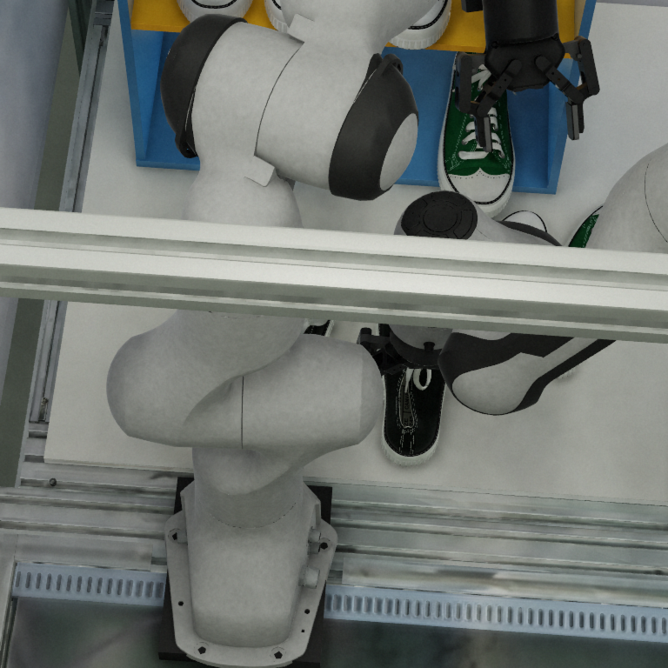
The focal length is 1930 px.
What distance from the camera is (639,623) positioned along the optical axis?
206.7 centimetres

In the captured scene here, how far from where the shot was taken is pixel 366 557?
82.75 inches

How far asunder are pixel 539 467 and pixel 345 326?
0.282 m

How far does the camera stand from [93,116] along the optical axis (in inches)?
95.00

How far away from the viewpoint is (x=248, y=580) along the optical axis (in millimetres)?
1968

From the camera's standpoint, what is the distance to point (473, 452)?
2.170 m

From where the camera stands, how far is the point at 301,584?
2008mm

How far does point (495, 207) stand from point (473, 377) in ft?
1.825

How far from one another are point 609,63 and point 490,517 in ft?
2.111

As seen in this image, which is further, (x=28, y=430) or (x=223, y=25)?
(x=28, y=430)

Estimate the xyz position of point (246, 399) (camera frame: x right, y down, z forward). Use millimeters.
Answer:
(-79, 60, 1746)

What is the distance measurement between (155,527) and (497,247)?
41.74 inches

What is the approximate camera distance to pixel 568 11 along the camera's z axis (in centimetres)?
212.9

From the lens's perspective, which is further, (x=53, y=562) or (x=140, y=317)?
(x=140, y=317)

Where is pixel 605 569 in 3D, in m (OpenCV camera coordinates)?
(0.298, 0.258, 2.110)

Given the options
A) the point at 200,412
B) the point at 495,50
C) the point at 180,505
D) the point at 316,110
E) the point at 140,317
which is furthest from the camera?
the point at 140,317

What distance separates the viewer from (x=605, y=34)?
2.468 meters

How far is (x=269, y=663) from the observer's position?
2009 millimetres

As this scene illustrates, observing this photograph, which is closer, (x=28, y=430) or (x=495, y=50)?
(x=495, y=50)

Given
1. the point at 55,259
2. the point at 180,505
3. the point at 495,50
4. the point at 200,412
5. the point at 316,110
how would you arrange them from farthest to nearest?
the point at 180,505, the point at 495,50, the point at 200,412, the point at 316,110, the point at 55,259

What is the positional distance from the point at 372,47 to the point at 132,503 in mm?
750

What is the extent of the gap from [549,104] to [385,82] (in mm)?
887

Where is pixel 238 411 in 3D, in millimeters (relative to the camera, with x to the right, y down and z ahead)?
(-86, 71, 1749)
